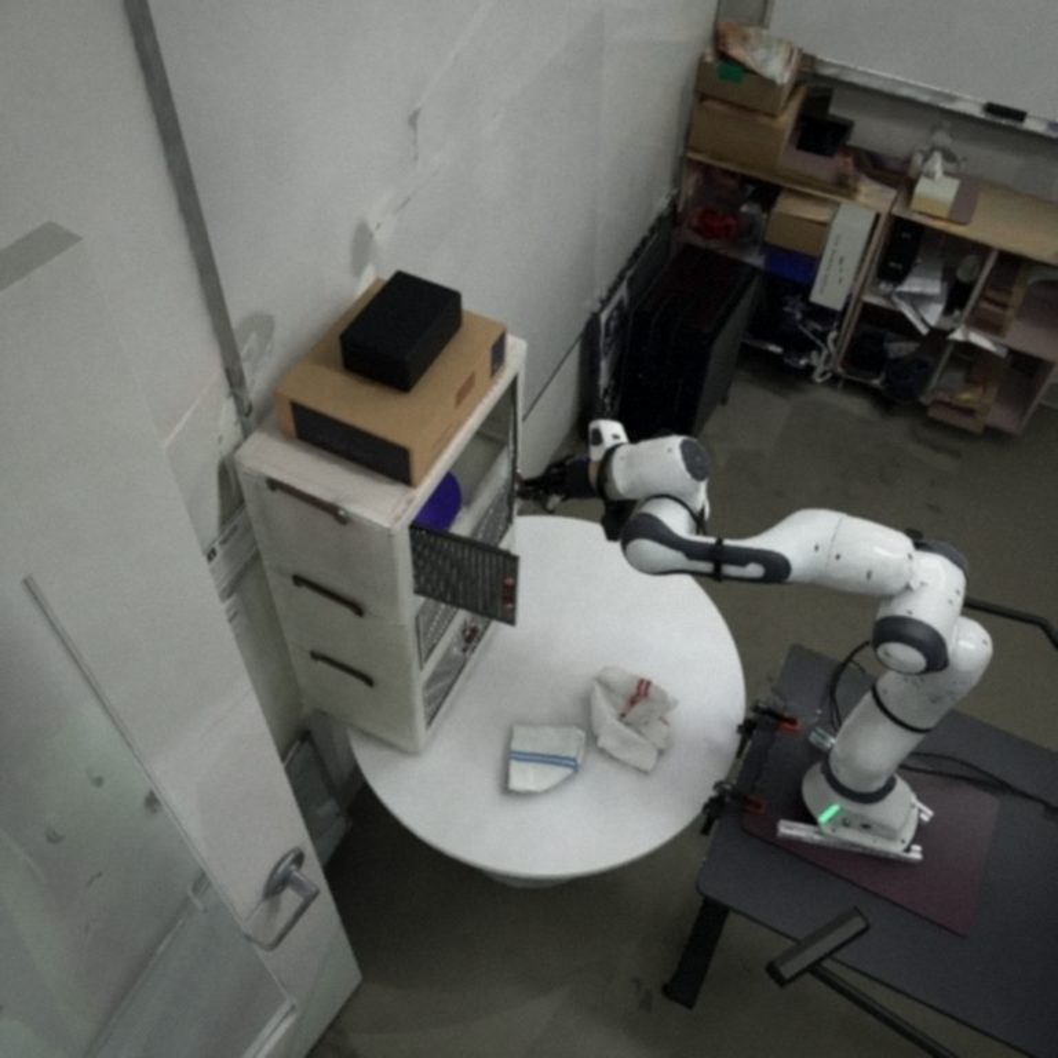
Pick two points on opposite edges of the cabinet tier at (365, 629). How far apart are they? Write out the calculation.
Real span ≈ 33.5 cm
Edge pixels: (274, 599), (439, 654)
Span in pixels = sqrt((439 - 274)^2 + (654 - 599)^2) = 174 px
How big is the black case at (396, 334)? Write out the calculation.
Real span ≈ 19.2 cm
Edge pixels: (363, 377), (437, 283)
Span in pixels = sqrt((437 - 363)^2 + (377 - 283)^2) = 120 px
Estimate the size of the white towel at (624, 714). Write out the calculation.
Real span ≈ 18.9 cm
Edge pixels: (591, 698), (669, 737)
Span in pixels = sqrt((669 - 591)^2 + (737 - 698)^2) = 87 px
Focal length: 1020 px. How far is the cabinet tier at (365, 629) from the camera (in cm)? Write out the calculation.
Distance from the camera = focal length * real span / span in pixels = 1020 * 33.5 / 174 = 196.4 cm
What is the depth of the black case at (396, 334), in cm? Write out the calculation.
Distance from the camera = focal length * real span / span in pixels = 1020 * 19.2 / 120 = 163.2 cm
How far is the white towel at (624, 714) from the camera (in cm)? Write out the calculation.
Distance from the camera = focal length * real span / span in pixels = 1020 * 18.9 / 87 = 221.6 cm
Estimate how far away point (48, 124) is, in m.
1.08
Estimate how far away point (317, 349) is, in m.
1.62
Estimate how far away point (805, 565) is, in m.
1.49
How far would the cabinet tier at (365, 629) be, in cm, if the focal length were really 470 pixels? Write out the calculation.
Distance from the camera = focal length * real span / span in pixels = 470 * 33.5 / 174 = 90.5 cm
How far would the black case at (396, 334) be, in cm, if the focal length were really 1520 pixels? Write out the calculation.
Distance from the camera = focal length * real span / span in pixels = 1520 * 19.2 / 120 = 243.2 cm
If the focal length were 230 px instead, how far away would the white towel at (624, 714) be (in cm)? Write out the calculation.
Distance from the camera = focal length * real span / span in pixels = 230 * 18.9 / 87 = 50.0 cm
